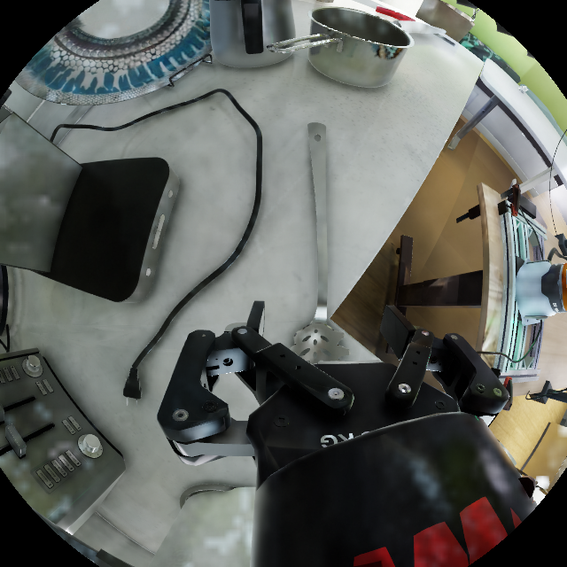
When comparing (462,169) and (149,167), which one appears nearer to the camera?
(149,167)

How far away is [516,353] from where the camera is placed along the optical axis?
37.9 centimetres

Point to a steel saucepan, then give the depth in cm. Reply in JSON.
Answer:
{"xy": [349, 55], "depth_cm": 20.9}

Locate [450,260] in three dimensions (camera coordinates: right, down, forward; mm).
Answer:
(1045, -147, 1193)

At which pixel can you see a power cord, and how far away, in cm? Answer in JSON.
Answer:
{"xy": [133, 384], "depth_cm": 21.3}

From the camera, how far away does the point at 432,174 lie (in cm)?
124.5

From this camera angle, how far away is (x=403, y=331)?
0.12 meters

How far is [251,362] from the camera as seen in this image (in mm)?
112

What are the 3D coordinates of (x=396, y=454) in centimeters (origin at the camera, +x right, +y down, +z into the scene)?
(2.0, 3.0, 3.0)

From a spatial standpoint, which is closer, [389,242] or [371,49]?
[371,49]

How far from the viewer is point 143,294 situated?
0.752 ft

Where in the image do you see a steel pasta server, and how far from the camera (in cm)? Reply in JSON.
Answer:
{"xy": [320, 314], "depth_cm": 21.7}

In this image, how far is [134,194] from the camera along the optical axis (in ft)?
0.70

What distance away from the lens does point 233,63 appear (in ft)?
0.87

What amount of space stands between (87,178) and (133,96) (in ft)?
0.55

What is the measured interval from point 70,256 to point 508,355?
0.89 meters

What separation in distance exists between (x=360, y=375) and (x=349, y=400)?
0.078 feet

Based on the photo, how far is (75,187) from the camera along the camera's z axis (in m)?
0.21

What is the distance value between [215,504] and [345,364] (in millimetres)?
277
